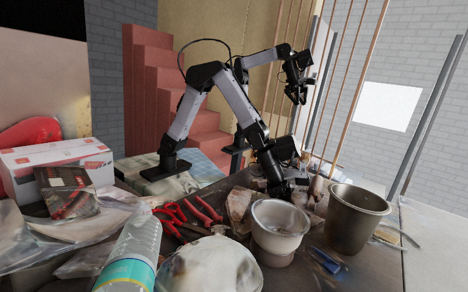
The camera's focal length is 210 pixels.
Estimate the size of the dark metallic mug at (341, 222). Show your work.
True span ≈ 18.1 cm
Edges: (326, 242), (367, 189)
Span in pixels = √((367 − 326)² + (242 − 189)²) = 67 px
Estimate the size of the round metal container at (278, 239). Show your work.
True span ≈ 15.5 cm
Edges: (257, 259), (288, 202)
Span in pixels = √((288 − 257)² + (259 − 202)²) = 65 px
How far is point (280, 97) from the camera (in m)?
1.91
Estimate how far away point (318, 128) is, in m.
1.73
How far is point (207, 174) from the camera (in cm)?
99.8
